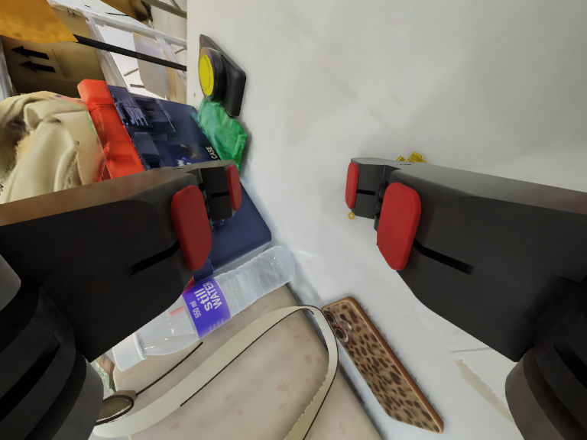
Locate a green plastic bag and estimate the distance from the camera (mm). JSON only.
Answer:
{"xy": [224, 135], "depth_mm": 293}

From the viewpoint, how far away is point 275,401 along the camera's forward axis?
0.23 meters

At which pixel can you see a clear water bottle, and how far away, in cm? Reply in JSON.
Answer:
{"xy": [202, 301], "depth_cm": 20.9}

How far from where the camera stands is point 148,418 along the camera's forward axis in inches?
6.70

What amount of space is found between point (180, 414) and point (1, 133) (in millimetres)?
393

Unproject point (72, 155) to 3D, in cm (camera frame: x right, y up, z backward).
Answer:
(-27.4, 8.0, -22.3)

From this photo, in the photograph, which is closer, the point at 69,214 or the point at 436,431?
the point at 69,214

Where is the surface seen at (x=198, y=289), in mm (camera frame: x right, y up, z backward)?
(-116, -86, -219)

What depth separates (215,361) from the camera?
205mm

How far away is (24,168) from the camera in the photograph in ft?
0.71

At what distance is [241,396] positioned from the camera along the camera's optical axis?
22.7 cm

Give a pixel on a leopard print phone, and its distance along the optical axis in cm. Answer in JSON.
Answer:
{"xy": [347, 329], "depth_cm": 23.7}

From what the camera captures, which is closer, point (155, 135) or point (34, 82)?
point (155, 135)

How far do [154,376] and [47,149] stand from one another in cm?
30.5

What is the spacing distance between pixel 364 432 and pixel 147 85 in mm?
2016

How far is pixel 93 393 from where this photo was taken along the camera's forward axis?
40mm

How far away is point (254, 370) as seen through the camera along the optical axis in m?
0.24

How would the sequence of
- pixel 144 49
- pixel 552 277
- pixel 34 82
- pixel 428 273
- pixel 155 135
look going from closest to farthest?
pixel 552 277 < pixel 428 273 < pixel 155 135 < pixel 34 82 < pixel 144 49

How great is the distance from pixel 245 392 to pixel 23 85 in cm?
132.6

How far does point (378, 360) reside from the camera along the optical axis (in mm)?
212
